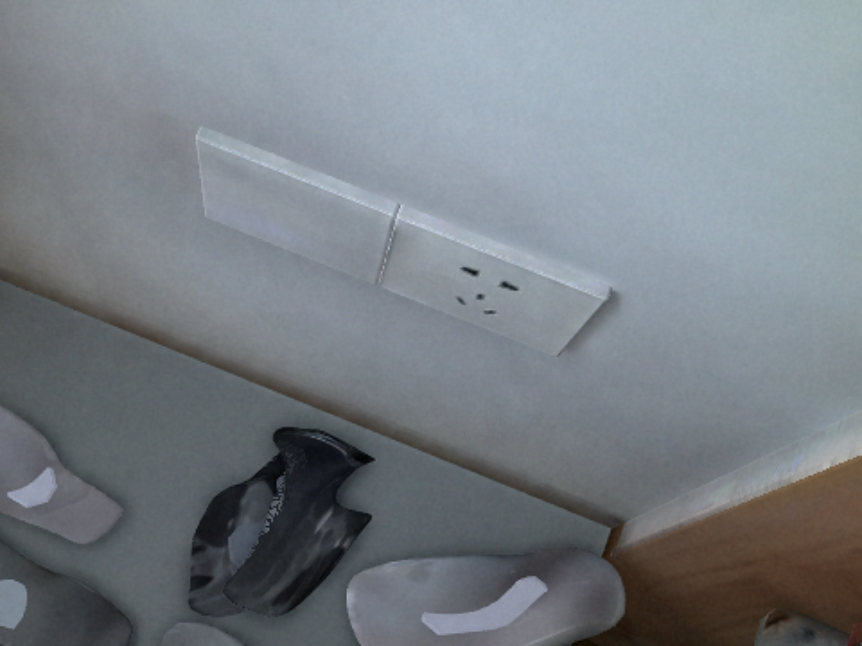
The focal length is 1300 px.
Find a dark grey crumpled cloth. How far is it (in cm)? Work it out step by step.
Pixel: (282, 514)
Edges: (211, 615), (342, 441)
Apparent size = √((342 − 211)² + (615 − 441)²) = 218 px
True size ≈ 12.9 cm
Depth = focal length × true size / apparent size = 1300 × 12.9 / 218 = 76.9 cm
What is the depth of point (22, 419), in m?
0.79
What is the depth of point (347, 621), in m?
0.77
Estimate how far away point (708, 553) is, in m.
0.69
